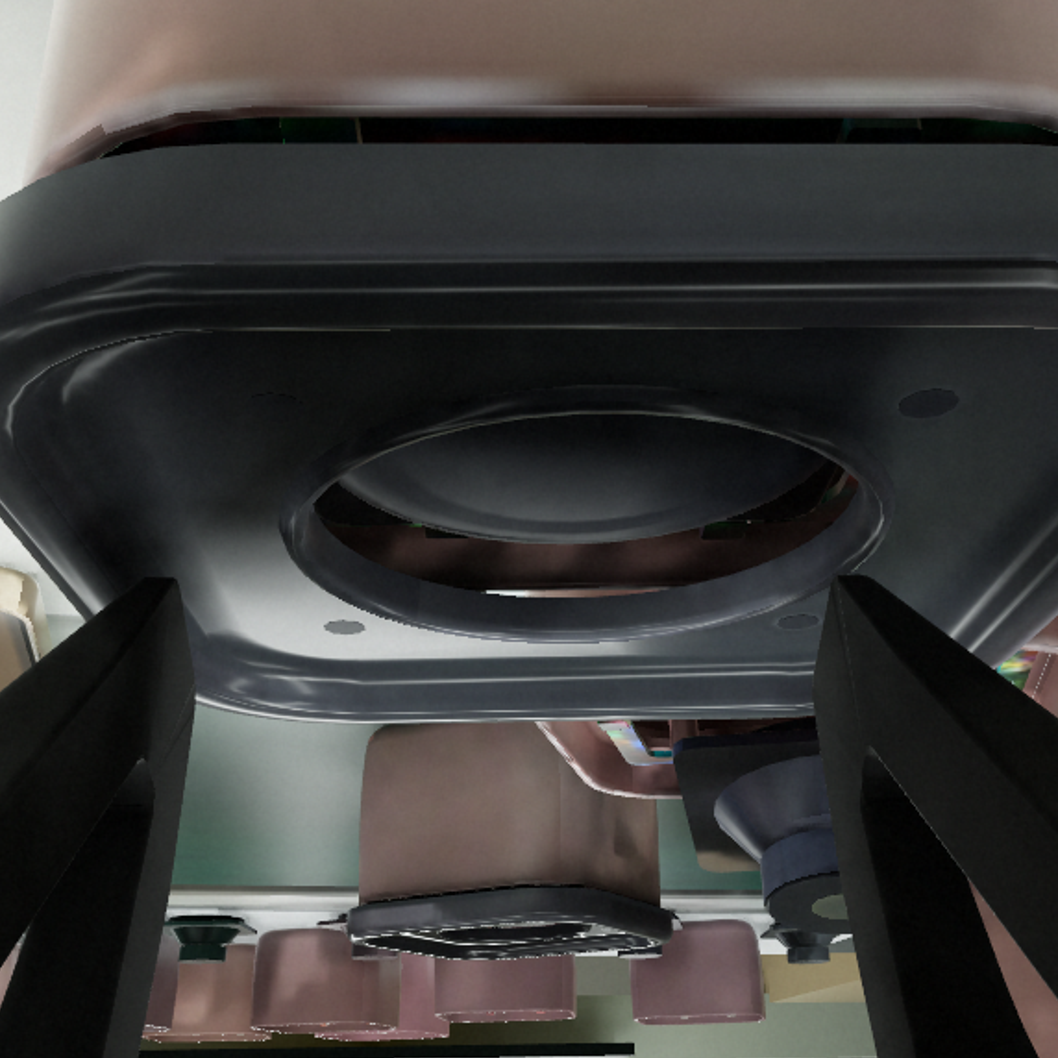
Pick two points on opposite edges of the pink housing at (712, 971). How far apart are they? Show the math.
Physical span ~ 8.5 cm
Opposite edges: (629, 975), (761, 969)
Span in the image = sqrt((761 - 629)**2 + (975 - 969)**2) = 132 px
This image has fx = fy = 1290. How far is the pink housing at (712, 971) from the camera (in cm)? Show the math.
Distance = focal length * physical span / span in the image = 1290 * 8.5 / 132 = 83.1 cm
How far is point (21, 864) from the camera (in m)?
0.073
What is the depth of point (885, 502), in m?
0.101
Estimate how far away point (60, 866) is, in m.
0.079
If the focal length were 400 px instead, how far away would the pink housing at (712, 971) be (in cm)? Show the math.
Distance = focal length * physical span / span in the image = 400 * 8.5 / 132 = 25.8 cm
